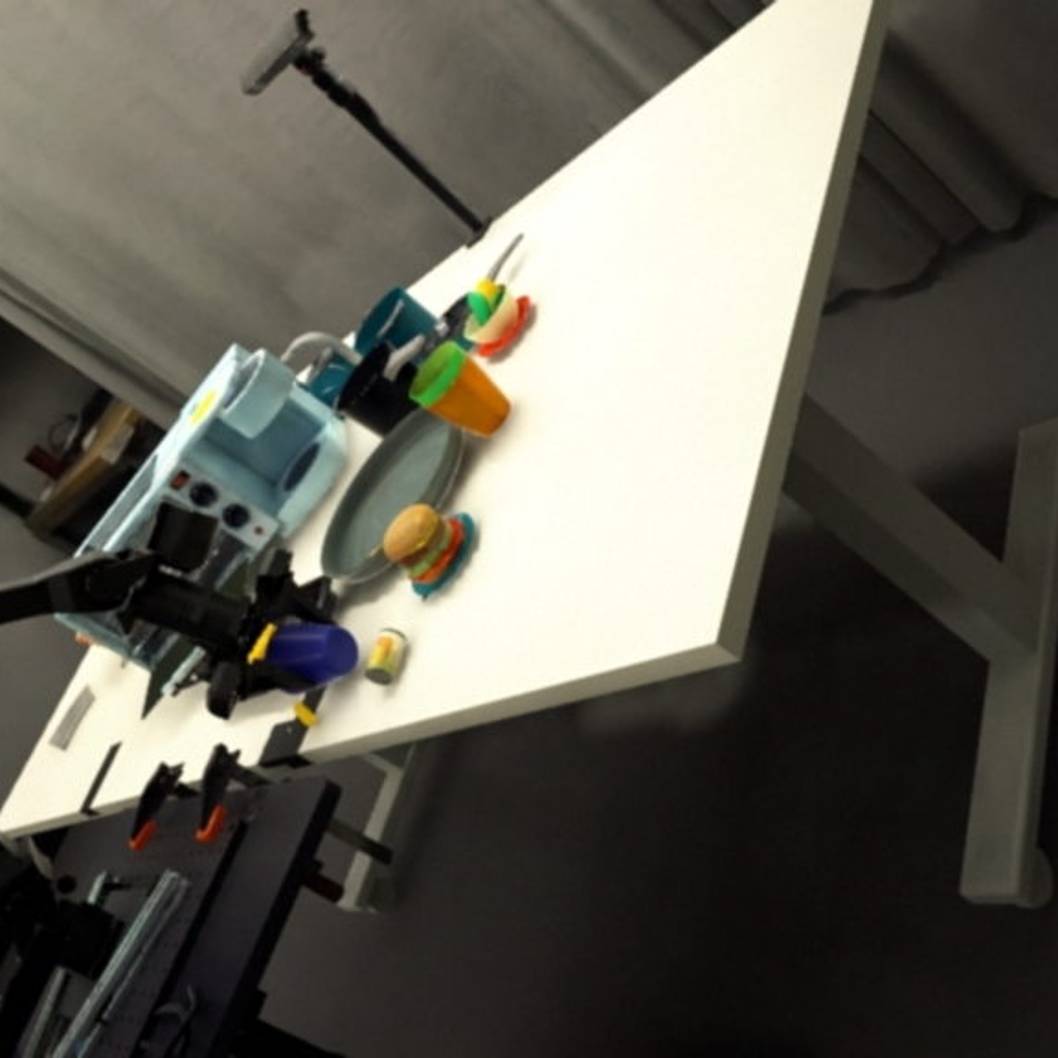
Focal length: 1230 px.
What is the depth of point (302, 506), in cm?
175.6
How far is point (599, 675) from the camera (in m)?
0.937
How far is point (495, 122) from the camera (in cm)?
231.4
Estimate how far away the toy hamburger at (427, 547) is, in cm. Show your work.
True size: about 7.4 cm
Opposite edges: (389, 528), (453, 560)
Size in the image = sqrt((453 - 389)^2 + (560 - 528)^2) = 72 px
Distance from the camera = focal length * true size / size in the image = 1230 * 7.4 / 72 = 126.4 cm
